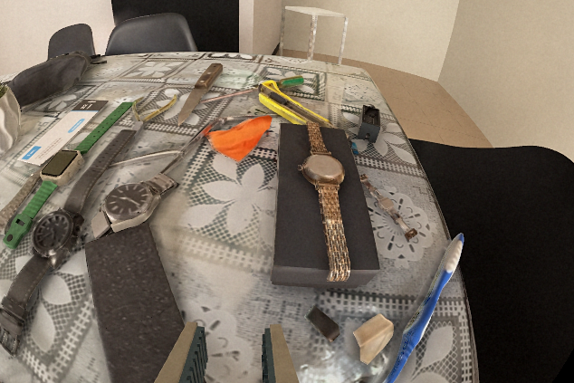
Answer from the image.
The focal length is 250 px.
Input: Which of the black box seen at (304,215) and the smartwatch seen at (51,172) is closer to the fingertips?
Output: black box
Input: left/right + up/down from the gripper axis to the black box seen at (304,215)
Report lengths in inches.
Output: 1.6 to the right, 1.5 up
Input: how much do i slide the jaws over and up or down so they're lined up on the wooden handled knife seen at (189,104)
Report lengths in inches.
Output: 3.1 to the left, 5.9 up
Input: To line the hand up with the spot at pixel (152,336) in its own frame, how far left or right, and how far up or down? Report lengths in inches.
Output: 2.1 to the left, 1.3 down
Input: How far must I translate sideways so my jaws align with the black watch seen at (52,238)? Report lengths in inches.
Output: 6.1 to the left
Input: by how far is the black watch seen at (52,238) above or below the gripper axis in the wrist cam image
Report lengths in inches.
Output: 0.5 up
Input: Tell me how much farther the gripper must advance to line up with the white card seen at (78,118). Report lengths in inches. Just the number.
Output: 9.5
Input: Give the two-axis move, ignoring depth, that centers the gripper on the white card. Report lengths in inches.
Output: 10.1 to the left, 5.5 up
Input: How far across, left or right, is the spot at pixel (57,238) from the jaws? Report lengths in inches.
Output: 5.9 to the left
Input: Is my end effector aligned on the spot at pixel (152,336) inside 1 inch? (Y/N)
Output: N
